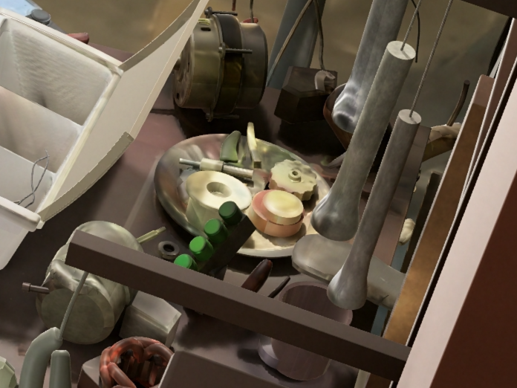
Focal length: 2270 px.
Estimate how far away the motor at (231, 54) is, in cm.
217.8
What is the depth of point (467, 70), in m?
3.32
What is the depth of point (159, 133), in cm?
217.3
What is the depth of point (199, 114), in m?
2.21
